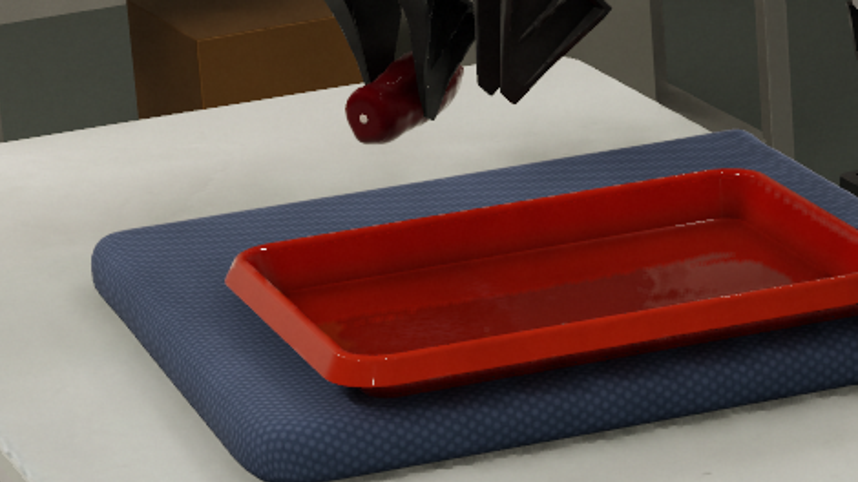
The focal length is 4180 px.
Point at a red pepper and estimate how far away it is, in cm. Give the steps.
Position in the image: (395, 110)
Endpoints: (375, 80), (405, 133)
Size in the image = sqrt((405 - 375)**2 + (133 - 80)**2) = 61 px
Real size ~ 3.9 cm
Distance = focal length * real size / size in the image = 4180 * 3.9 / 61 = 267.2 cm
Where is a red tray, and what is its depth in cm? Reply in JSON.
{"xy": [592, 263], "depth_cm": 246.1}
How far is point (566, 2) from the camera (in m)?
2.444
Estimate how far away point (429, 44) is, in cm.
272.9
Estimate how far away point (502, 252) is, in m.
2.493
